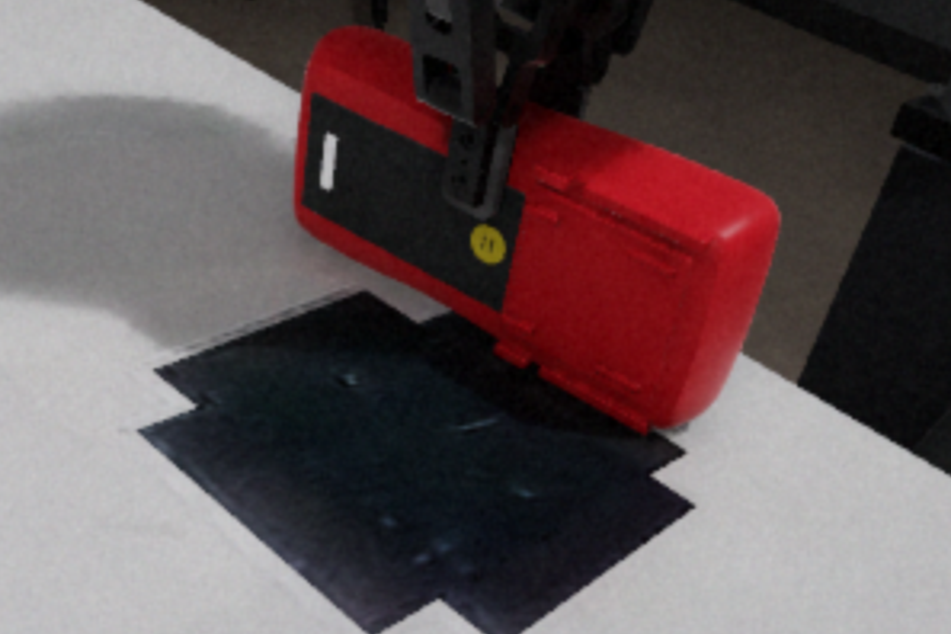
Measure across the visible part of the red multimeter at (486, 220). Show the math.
Physical size ≈ 18.5 cm
Endpoints: (298, 139), (745, 331)
Apparent size = sqrt((745 - 298)^2 + (331 - 139)^2) = 486 px
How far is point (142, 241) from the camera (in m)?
0.51
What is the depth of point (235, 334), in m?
0.46
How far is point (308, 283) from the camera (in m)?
0.50
